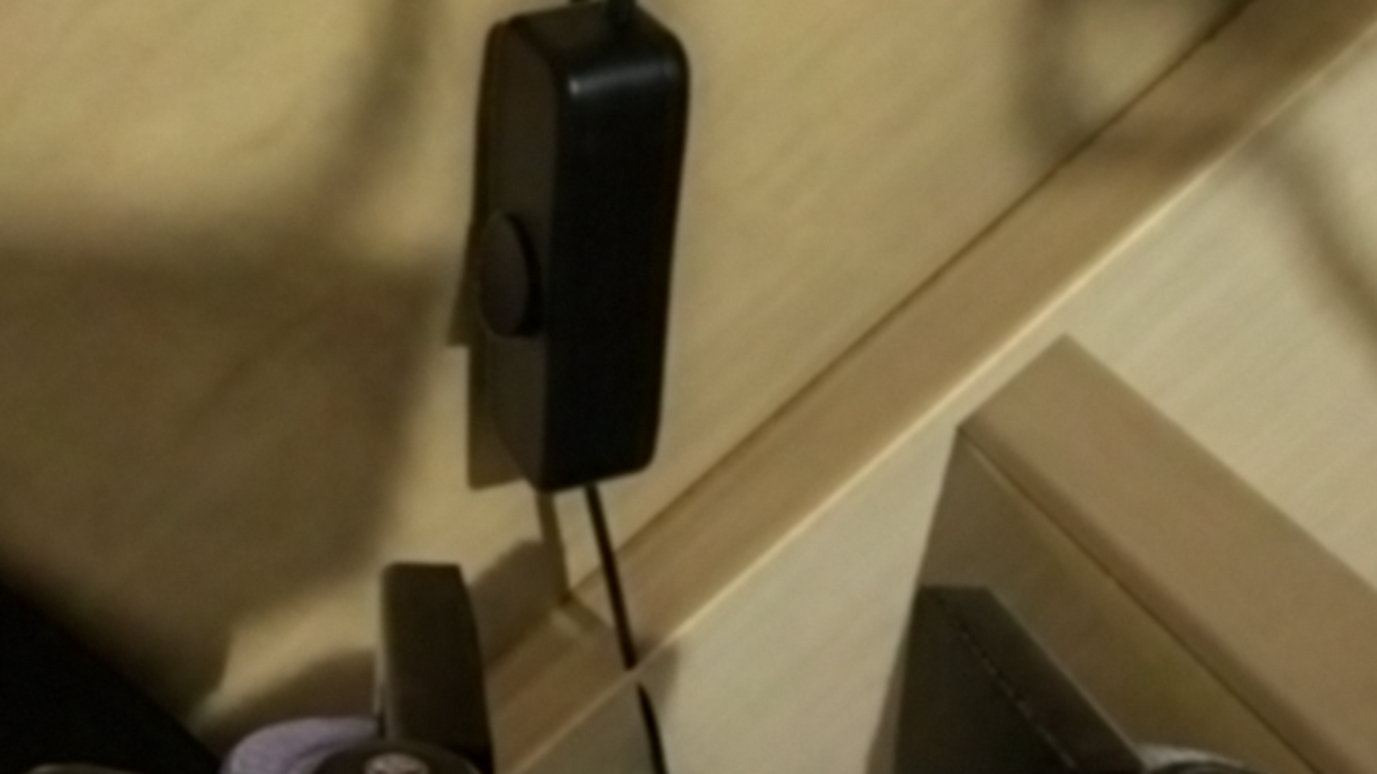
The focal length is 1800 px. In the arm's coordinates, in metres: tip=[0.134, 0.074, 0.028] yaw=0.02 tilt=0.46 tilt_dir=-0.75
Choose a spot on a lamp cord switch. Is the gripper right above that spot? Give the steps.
Lamp cord switch: at (570, 390)
Spot straight below the gripper: (424, 301)
Offset right in the image ≈ 0.010 m
Offset up in the image ≈ -0.001 m
Image right, in the arm's axes = (cos(yaw), sin(yaw)) = (cos(0.02), sin(0.02)) = (1.000, 0.020)
Image up, in the arm's axes = (-sin(yaw), cos(yaw)) = (-0.020, 1.000)
Move = offset right · image right + offset up · image up = 0.010 · (1.000, 0.020) + (-0.001) · (-0.020, 1.000) = (0.010, -0.001) m
Target = tip + move = (0.134, 0.074) + (0.010, -0.001) = (0.144, 0.073) m
Distance to move = √(0.010² + (-0.001)²) = 0.010 m
Lined up (within 0.02 m)? 0.010 < 0.02, so yes
